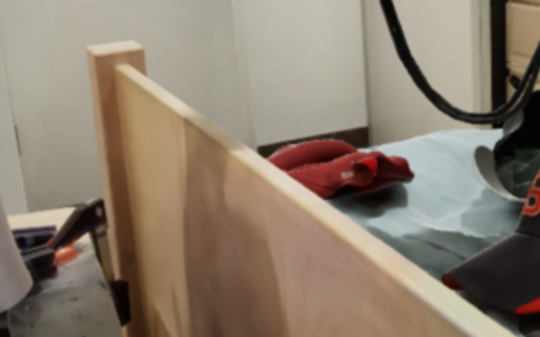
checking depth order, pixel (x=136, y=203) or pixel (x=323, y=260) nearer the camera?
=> Closer: pixel (x=323, y=260)
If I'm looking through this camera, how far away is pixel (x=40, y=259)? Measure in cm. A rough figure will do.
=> It's about 90 cm away.
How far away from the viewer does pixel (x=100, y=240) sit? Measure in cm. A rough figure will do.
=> It's roughly 101 cm from the lens.
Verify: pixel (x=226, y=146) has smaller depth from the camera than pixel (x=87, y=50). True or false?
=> True
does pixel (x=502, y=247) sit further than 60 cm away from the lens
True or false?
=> True
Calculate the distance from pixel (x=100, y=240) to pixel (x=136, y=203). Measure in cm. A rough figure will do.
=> I get 22 cm.
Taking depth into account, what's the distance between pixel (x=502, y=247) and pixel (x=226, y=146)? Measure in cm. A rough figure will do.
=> It comes to 25 cm.
